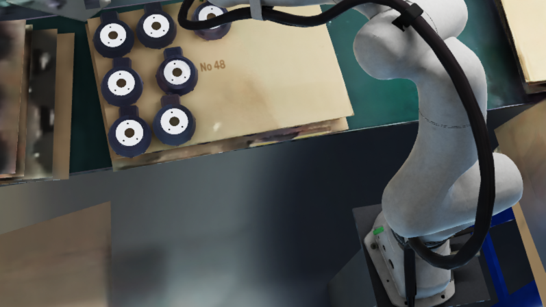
how wide would u say the round housing at pixel 103,41 is
Report lengths in m.
=> 0.09
What's the grasp width for the uncapped housing at pixel 172,104? Report lengths in m.
=> 0.09
how far the uncapped housing at pixel 172,104 from the round housing at pixel 103,41
Report lengths in m.
=> 0.22
